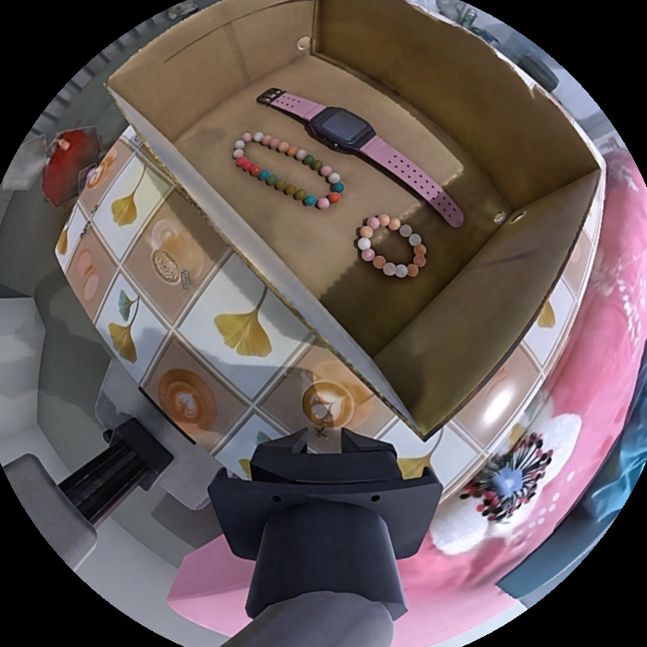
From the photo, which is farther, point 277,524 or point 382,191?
point 382,191

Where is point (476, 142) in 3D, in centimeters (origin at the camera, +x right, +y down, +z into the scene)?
(14.8, -17.5, 15.4)

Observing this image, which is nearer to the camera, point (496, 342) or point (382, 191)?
point (496, 342)

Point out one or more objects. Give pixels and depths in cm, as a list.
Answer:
- orange pink bead bracelet [417,250]: 17.5 cm
- multicolour bead bracelet [269,140]: 16.9 cm
- pink strap watch [342,120]: 15.9 cm

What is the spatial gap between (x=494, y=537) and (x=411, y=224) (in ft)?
1.370

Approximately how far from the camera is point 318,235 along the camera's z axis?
183 millimetres

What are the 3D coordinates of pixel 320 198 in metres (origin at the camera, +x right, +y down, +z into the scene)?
(-0.003, -0.102, 0.180)

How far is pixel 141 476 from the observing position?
36.5cm

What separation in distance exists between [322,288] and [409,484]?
146 millimetres

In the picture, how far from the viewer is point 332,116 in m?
0.159

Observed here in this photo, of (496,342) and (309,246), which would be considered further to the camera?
(309,246)

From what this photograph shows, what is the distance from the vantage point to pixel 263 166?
0.583 feet

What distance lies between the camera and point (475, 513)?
177 mm

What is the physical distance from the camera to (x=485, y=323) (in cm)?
9.7

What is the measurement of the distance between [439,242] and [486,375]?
14.6 cm

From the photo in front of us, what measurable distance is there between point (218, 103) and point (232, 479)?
12.84 inches

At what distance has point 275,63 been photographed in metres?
0.155

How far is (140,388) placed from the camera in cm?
45.8
